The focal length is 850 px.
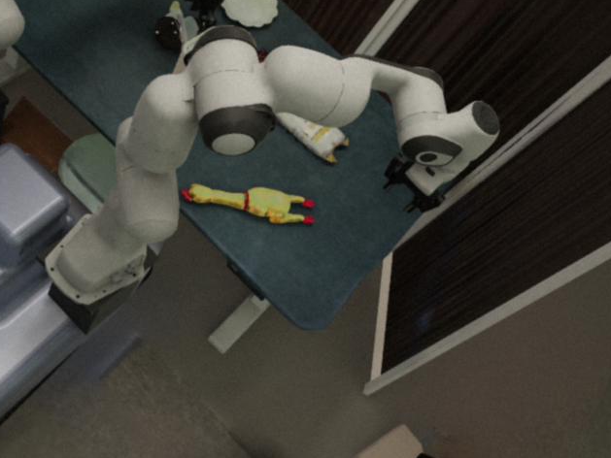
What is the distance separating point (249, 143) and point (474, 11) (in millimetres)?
1092

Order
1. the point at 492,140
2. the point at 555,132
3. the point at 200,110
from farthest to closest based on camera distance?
the point at 555,132 → the point at 492,140 → the point at 200,110

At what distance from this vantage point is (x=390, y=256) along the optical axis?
2.965m

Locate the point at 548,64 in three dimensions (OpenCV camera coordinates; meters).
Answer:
(0.616, -0.418, 2.151)

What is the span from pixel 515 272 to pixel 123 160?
1.082 metres

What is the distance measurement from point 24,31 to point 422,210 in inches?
41.42

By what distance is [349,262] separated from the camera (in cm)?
212.0

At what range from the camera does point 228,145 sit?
1.308 meters

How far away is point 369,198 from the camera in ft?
7.308

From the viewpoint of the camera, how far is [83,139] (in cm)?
224.8

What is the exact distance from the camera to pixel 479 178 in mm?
2498

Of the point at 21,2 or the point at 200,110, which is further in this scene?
the point at 21,2

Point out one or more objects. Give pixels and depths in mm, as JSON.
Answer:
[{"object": "yellow rubber chicken", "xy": [261, 205], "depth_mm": 2029}, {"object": "white flower-shaped plate", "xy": [241, 3], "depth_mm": 2332}]

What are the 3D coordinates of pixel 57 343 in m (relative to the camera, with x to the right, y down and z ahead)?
(-0.607, 0.280, 2.089)

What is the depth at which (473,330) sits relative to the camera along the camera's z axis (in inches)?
88.52

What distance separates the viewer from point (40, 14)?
81.60 inches

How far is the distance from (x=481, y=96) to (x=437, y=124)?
886mm

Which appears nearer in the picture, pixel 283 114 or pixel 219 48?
pixel 219 48
